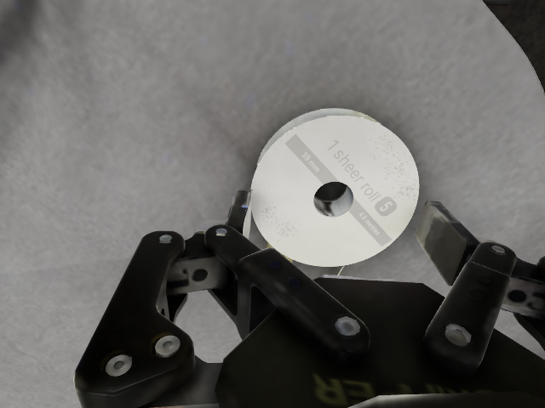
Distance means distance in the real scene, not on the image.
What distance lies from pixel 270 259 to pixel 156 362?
40 millimetres

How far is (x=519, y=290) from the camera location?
112 millimetres

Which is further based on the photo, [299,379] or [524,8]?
[524,8]

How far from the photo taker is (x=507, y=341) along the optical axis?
0.081 meters

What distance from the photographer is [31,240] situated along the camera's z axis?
19.8 cm

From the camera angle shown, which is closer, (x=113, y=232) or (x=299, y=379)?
(x=299, y=379)

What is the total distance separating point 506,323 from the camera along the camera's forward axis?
0.217 m

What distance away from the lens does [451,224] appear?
0.133 meters

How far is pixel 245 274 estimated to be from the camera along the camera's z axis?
9.5 centimetres

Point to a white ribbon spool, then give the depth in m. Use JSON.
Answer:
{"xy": [362, 157], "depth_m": 0.147}

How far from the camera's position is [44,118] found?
16.5cm

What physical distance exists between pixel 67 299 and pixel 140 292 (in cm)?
17.6

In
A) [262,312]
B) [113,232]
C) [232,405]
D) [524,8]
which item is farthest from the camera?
[524,8]

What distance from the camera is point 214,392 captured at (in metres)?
0.071

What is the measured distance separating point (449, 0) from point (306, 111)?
0.248 ft

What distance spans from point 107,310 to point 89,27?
134 millimetres

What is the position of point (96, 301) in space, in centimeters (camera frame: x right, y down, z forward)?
(-12.1, 6.7, 21.9)

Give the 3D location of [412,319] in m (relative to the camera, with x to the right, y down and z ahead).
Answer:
(0.037, 0.031, 0.085)
